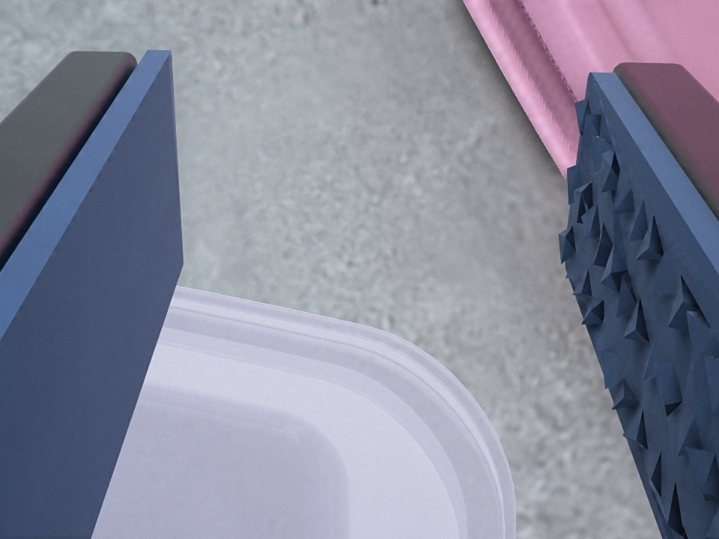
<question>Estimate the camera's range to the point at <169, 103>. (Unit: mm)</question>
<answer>89mm from the camera.</answer>
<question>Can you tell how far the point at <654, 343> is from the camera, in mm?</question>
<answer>Looks like 67mm.</answer>
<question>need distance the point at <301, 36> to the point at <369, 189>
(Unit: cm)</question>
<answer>Estimated: 2.7cm.</answer>
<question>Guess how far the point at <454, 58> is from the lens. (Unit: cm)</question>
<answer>Roughly 16.8cm.</answer>
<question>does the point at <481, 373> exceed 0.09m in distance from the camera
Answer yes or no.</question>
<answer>yes</answer>
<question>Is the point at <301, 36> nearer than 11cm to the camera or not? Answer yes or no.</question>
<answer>no</answer>
